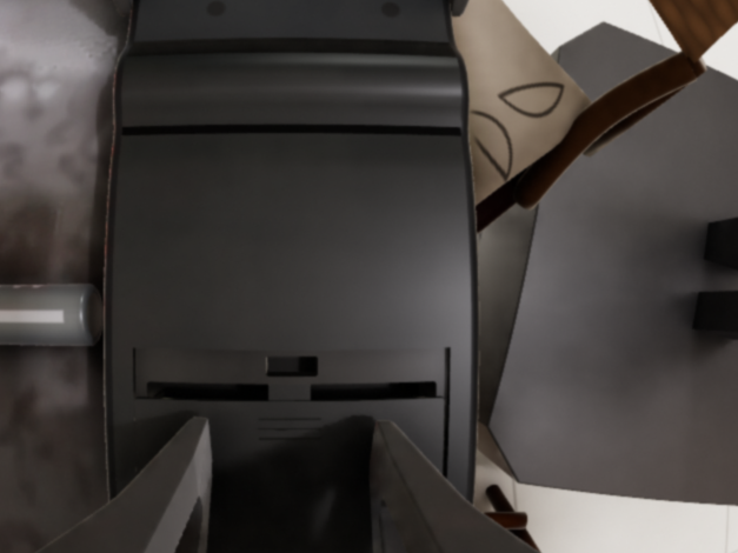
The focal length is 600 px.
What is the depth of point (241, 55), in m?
0.119
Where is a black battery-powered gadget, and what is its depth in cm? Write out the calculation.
Pixel: (263, 246)
Endpoints: (110, 164), (471, 164)
Size in pixels = 471 - 110 = 361 px
Actual size: about 7.4 cm
Depth = focal length * actual size / size in pixels = 600 * 7.4 / 361 = 12.3 cm
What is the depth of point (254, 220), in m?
0.115
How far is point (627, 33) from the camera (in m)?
0.691
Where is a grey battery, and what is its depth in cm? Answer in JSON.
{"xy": [18, 307], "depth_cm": 12.3}
